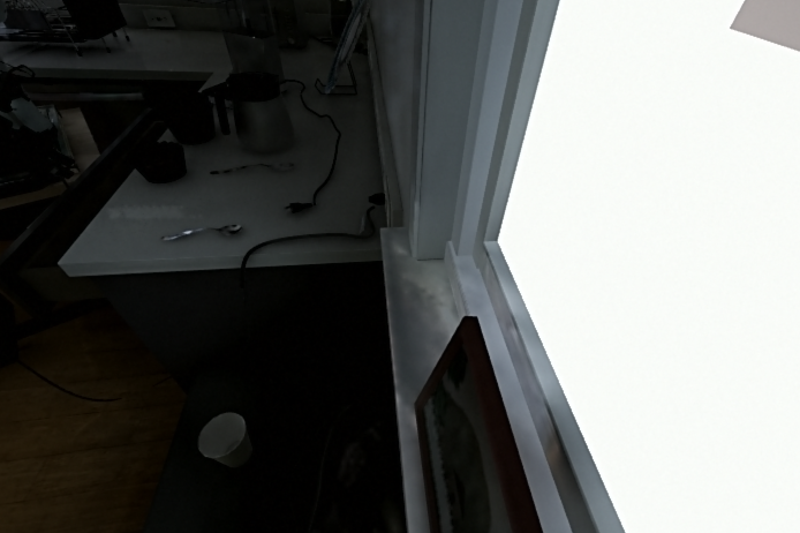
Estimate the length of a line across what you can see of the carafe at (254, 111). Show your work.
True size ≈ 17.7 cm
Edge pixels: (219, 121), (285, 104)
Apparent size = √((285 − 219)² + (121 − 104)²) = 68 px
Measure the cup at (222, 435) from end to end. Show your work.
True size ≈ 11.9 cm
Edge pixels: (203, 427), (252, 448)
Apparent size = √((252 − 203)² + (448 − 427)²) = 53 px
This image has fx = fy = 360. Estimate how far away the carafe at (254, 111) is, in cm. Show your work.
Depth = focal length × true size / apparent size = 360 × 17.7 / 68 = 93.7 cm
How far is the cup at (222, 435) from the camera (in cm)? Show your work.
Depth = focal length × true size / apparent size = 360 × 11.9 / 53 = 80.8 cm
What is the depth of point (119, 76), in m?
1.437
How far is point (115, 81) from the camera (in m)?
1.501
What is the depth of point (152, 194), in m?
0.864
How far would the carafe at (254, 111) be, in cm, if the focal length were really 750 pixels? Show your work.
Depth = focal length × true size / apparent size = 750 × 17.7 / 68 = 195.2 cm
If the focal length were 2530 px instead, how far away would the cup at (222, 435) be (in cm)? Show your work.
Depth = focal length × true size / apparent size = 2530 × 11.9 / 53 = 568.1 cm
